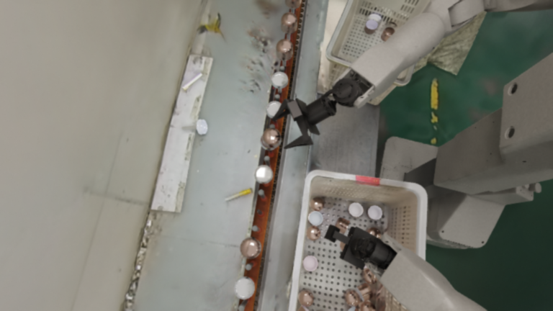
Question: How much further from the camera does the white round holder at x=200, y=129 appear to be than the bronze cap at x=268, y=140?
Options: 197 millimetres | 109 millimetres
Answer: 197 millimetres

Question: Depth estimate for the white strip at x=163, y=196, please.
Options: 2264 millimetres | 1513 millimetres | 1012 millimetres
Answer: 1012 millimetres

Question: Between the surface at x=271, y=106 and the surface at x=436, y=309, what's closest to the camera?
Options: the surface at x=436, y=309 | the surface at x=271, y=106
Answer: the surface at x=436, y=309

